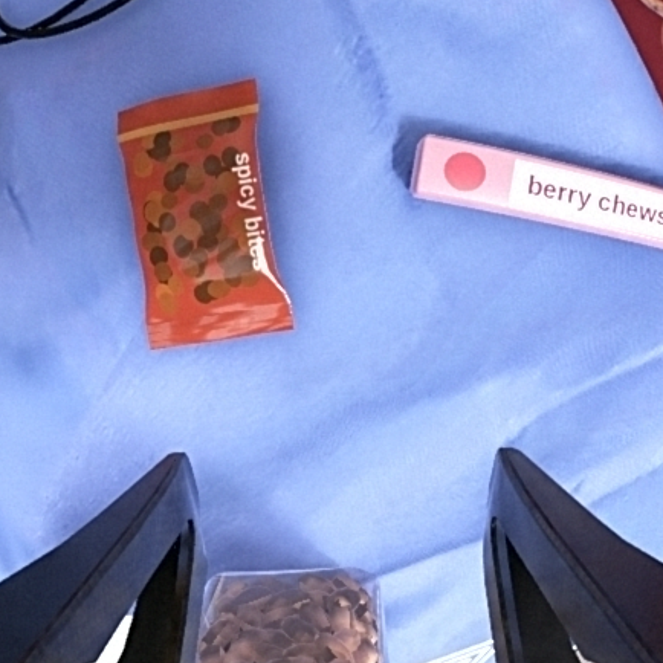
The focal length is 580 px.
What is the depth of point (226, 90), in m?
0.196
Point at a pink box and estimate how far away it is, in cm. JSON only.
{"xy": [512, 171], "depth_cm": 18.6}
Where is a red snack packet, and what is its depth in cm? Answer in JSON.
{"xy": [188, 176], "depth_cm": 19.3}
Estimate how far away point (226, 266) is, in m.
0.197
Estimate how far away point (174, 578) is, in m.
0.086
